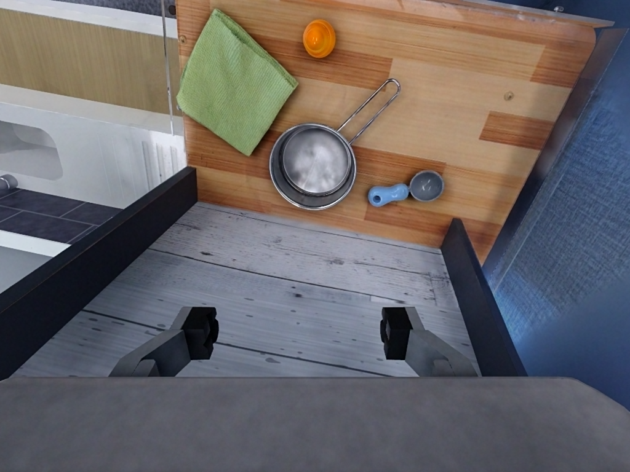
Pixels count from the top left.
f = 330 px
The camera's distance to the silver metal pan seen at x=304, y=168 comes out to 38.8 cm.
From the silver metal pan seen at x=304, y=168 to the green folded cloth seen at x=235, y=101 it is 10.4 cm.
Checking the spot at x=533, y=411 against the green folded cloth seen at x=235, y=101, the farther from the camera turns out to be the green folded cloth seen at x=235, y=101.
